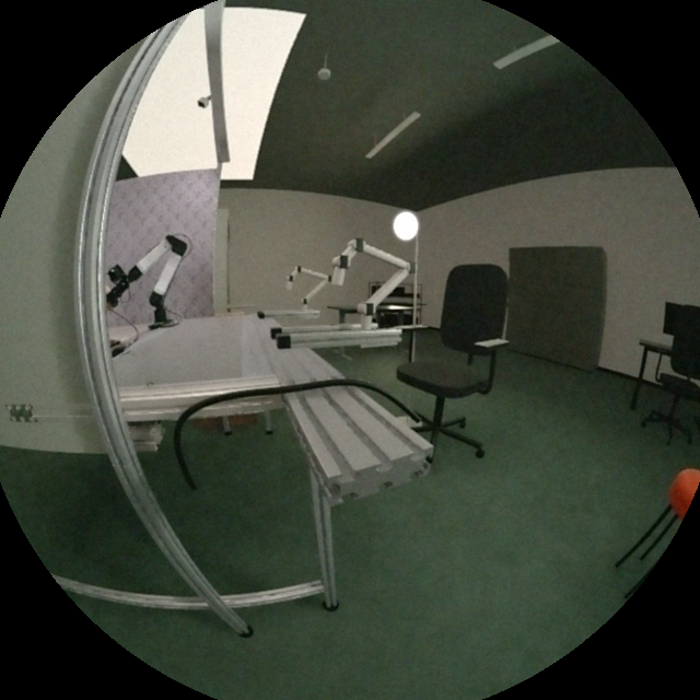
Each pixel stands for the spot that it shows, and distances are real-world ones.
I want to know how far the point at (176, 302) is from the point at (415, 525).
65.2 in
I want to know how far the point at (83, 337) is from the point at (139, 506).
9.6 in
I want to know how far the point at (351, 634) is from the point at (317, 620).
4.4 in
Where along the depth axis is the point at (176, 302), counting from the camera?
48.7 in
